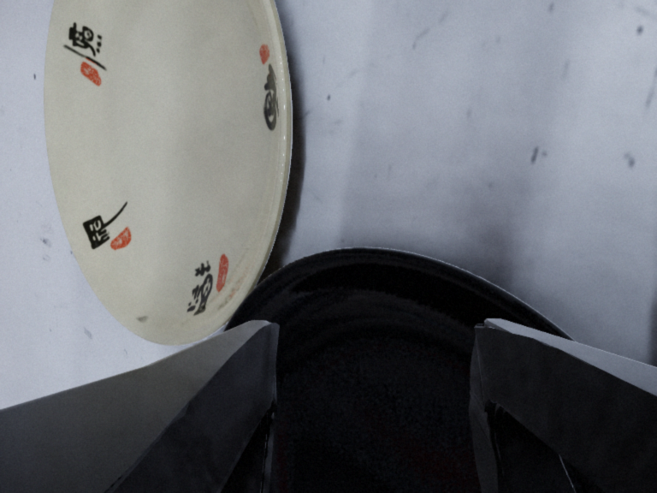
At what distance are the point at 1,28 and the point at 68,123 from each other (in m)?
0.122

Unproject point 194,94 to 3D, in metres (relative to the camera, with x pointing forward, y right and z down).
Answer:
(0.196, -0.046, -0.052)

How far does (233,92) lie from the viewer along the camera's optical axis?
0.182 m

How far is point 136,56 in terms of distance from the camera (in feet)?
0.717

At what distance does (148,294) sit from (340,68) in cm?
11.8

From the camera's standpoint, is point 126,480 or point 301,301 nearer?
point 126,480

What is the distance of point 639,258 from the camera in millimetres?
111

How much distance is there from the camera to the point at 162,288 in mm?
218

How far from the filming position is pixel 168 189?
0.214 m

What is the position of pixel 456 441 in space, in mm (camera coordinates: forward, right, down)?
(141, 31, 48)

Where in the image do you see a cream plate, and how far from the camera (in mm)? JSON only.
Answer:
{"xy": [167, 86], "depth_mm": 207}

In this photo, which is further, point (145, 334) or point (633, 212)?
point (145, 334)

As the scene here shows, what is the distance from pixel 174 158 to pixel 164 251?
0.036 meters

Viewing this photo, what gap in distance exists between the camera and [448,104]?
135 mm

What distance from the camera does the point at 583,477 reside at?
11.9 centimetres

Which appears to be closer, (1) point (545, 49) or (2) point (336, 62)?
(1) point (545, 49)

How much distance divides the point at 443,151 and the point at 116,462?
4.78 inches

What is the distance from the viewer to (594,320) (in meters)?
0.118
